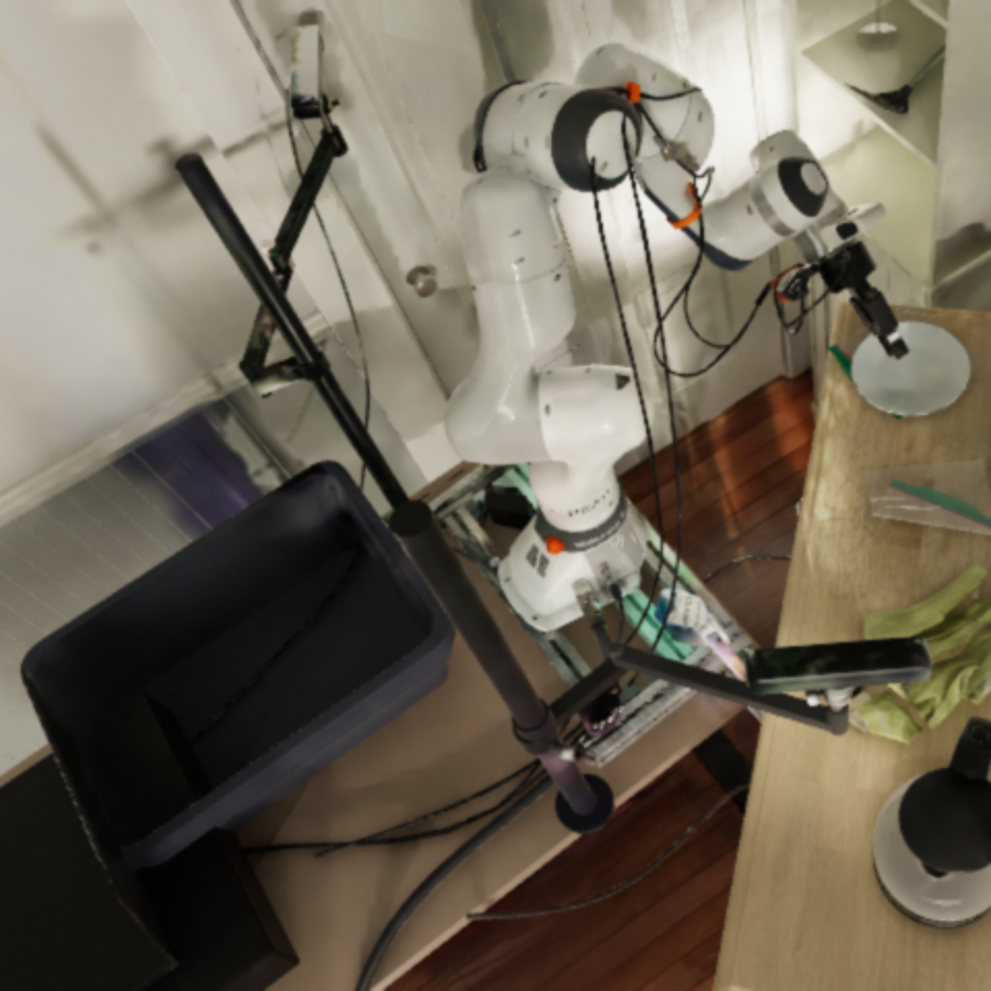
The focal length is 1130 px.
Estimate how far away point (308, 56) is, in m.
1.48
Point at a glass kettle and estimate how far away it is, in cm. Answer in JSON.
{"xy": [961, 824], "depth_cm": 115.8}
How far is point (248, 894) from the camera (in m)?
1.44
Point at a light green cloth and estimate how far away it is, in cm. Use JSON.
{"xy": [942, 694], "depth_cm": 137.7}
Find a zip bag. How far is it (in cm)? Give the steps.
Pixel: (942, 498)
Edge pixels: (871, 508), (990, 497)
Apparent size = √((990 - 871)² + (508 - 497)²) = 120 px
Real size ≈ 16.5 cm
Depth = focal length · real size / apparent size = 1130 · 16.5 / 120 = 155.4 cm
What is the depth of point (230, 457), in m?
2.04
